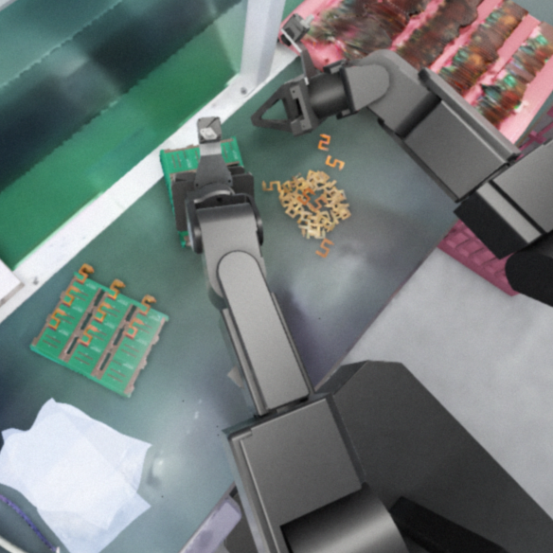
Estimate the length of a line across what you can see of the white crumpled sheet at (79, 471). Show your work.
Real size ≈ 17.0 cm
Edge pixels: (33, 425), (131, 521)
Apparent size = sqrt((131 - 33)^2 + (521 - 425)^2) = 137 px
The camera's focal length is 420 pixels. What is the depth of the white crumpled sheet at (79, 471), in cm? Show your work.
Depth = focal length * real size / apparent size = 420 * 17.0 / 137 = 52.1 cm
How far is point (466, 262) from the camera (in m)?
1.42
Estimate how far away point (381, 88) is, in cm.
50.1
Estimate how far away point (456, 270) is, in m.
1.43
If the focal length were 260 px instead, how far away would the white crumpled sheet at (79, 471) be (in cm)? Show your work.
Depth = focal length * real size / apparent size = 260 * 17.0 / 137 = 32.3 cm
